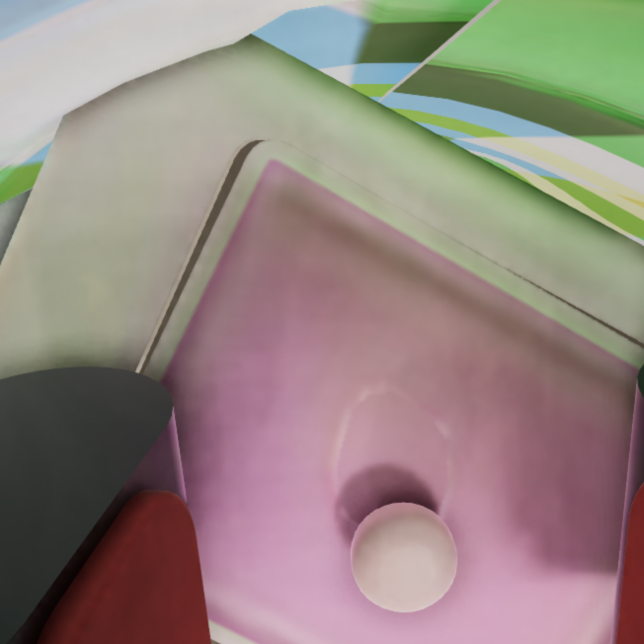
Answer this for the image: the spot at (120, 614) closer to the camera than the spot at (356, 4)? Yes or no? Yes.
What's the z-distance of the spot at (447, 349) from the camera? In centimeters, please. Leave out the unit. 10.3
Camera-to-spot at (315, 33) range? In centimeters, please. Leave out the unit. 11.3
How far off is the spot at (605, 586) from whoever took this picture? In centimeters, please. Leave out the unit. 10.9
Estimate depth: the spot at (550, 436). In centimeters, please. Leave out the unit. 10.5
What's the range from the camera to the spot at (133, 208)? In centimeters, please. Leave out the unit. 10.1
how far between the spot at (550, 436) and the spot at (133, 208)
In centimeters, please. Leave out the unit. 5.9
